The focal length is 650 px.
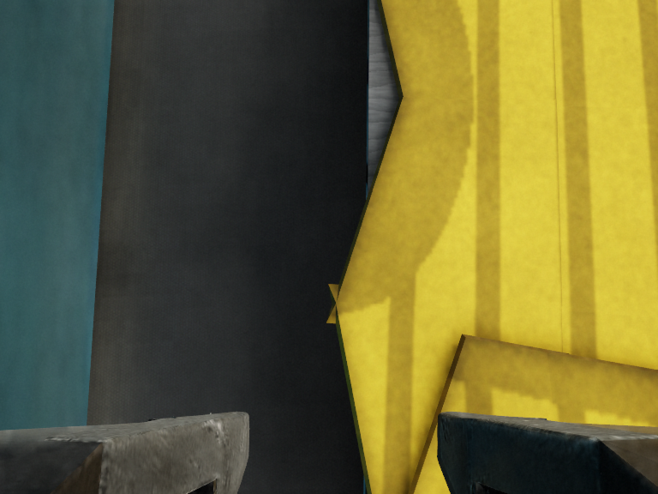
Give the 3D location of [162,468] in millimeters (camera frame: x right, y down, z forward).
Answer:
(-24, 32, 92)

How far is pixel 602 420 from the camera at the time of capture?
0.596ft

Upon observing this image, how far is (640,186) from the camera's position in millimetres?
206

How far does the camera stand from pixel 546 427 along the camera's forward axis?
9.1 cm

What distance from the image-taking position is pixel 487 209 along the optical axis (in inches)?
8.08

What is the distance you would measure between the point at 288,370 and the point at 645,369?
0.515 ft

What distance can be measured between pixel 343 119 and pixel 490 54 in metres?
0.120

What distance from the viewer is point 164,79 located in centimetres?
34.1

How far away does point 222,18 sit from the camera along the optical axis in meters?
0.350

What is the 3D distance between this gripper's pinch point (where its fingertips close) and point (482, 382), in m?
0.057

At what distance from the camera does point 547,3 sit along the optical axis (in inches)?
8.89

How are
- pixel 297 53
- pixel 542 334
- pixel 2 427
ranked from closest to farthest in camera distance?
1. pixel 542 334
2. pixel 2 427
3. pixel 297 53

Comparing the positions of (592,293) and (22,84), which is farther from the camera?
(22,84)

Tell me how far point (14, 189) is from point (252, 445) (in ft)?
0.488

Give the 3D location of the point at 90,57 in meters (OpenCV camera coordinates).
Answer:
(-0.114, -0.090, 0.308)

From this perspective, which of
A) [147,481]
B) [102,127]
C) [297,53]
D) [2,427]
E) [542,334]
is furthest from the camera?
[297,53]

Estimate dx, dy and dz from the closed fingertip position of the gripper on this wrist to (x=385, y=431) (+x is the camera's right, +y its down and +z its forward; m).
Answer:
(0.013, 0.011, 0.040)

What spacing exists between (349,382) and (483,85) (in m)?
0.108

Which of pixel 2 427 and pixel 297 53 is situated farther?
pixel 297 53

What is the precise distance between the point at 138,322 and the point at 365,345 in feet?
0.491

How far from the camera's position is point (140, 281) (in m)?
0.310

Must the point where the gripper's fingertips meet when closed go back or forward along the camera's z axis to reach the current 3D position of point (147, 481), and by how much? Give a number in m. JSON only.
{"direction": "back", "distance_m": 0.061}

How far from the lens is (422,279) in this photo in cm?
19.9

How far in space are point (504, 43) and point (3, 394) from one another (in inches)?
8.83

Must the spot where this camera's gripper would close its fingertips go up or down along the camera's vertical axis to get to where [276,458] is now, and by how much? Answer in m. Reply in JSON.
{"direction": "down", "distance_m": 0.051}

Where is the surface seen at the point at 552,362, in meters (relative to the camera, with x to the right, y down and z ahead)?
(0.065, 0.033, 0.186)

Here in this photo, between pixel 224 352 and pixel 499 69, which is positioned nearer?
pixel 499 69
